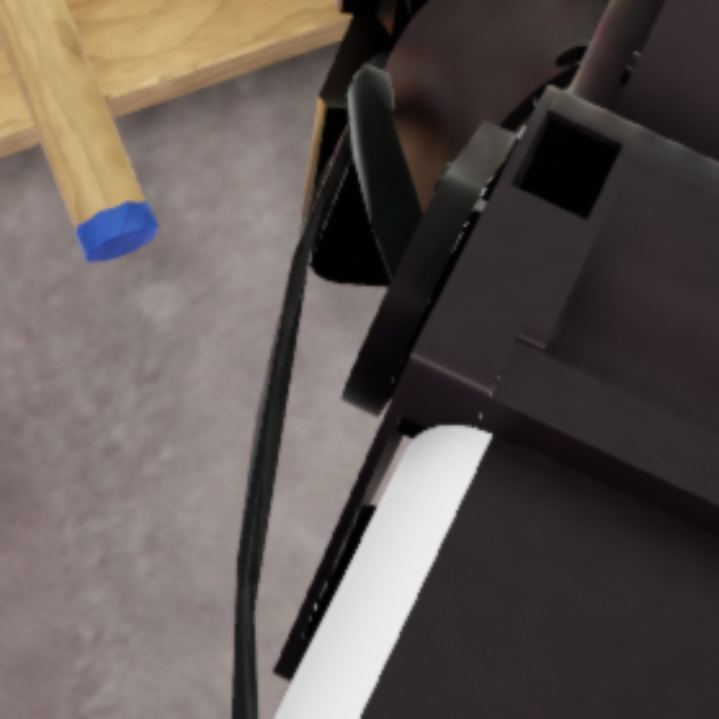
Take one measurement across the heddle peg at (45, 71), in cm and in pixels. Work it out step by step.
Physical size ≈ 1.4 cm
Opposite edges: (18, 82), (87, 55)
Apparent size = √((87 − 18)² + (82 − 55)²) = 74 px
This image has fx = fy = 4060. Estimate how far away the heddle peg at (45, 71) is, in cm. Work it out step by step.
Depth = focal length × physical size / apparent size = 4060 × 1.4 / 74 = 76.8 cm
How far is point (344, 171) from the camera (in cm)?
64.7
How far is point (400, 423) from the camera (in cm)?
46.8
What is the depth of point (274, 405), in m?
0.645
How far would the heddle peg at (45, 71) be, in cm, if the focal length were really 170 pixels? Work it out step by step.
Depth = focal length × physical size / apparent size = 170 × 1.4 / 74 = 3.2 cm
